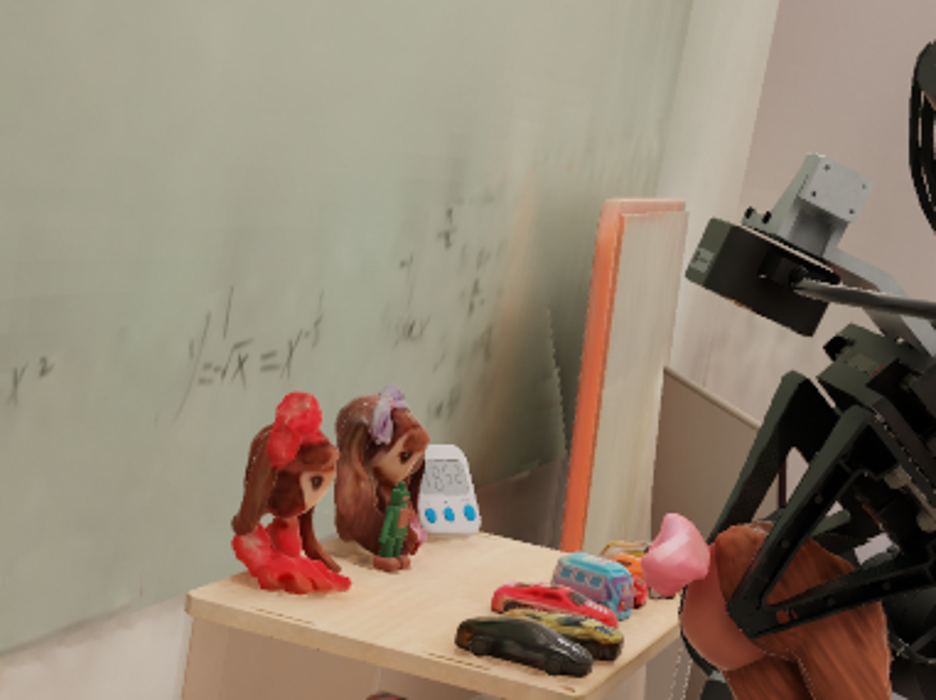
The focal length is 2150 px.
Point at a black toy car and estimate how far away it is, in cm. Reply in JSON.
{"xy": [502, 637], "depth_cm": 106.3}
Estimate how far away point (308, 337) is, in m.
1.582
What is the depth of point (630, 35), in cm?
223.9
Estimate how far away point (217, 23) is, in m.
1.320
